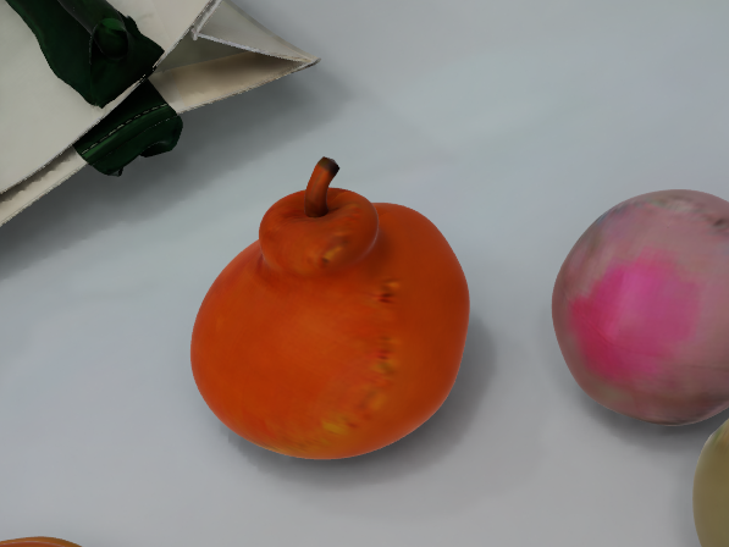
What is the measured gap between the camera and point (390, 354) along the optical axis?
0.434 metres

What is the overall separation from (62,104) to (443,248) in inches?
7.39

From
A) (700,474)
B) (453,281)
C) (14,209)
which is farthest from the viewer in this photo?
(14,209)

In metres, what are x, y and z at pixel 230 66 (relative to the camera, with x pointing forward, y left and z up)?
(0.585, 0.053, 0.082)

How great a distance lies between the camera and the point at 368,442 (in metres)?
0.442

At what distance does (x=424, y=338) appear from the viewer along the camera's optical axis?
44.1 centimetres

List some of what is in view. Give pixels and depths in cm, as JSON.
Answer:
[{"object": "pink round food", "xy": [662, 298], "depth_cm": 41.6}, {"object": "orange", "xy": [348, 337], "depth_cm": 43.3}]

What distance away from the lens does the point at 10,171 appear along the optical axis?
0.558 m

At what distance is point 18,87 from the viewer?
1.930 feet

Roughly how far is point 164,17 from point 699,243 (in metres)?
0.236

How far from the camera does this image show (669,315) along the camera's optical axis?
41.5 cm

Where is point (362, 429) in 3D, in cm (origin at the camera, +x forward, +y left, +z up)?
(43.6, 0.1, -4.6)

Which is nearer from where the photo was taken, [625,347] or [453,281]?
[625,347]

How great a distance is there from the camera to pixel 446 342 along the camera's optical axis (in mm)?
447

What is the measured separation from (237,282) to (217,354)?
2.3cm

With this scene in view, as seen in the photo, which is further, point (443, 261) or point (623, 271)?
point (443, 261)

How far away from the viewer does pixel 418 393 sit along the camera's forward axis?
0.438 m

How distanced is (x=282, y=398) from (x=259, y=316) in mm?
26
